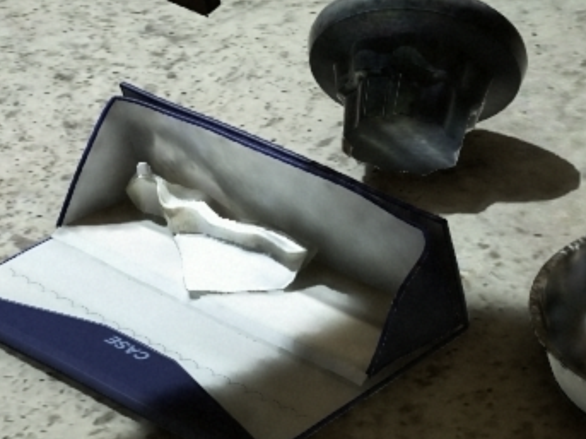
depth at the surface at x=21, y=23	44.6 in
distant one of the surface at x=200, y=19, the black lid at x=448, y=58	the surface at x=200, y=19
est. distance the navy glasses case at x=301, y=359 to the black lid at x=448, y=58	6.3 in
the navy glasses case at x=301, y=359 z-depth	34.8 in
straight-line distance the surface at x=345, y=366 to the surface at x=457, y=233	4.7 in
